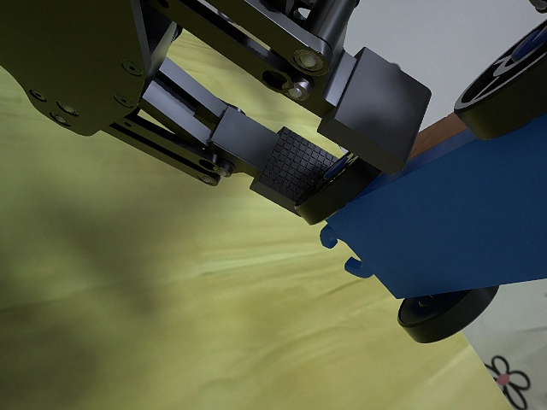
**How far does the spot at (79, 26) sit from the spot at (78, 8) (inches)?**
0.2 inches

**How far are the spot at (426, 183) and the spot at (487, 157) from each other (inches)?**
0.7 inches

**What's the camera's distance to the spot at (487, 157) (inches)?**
3.6 inches

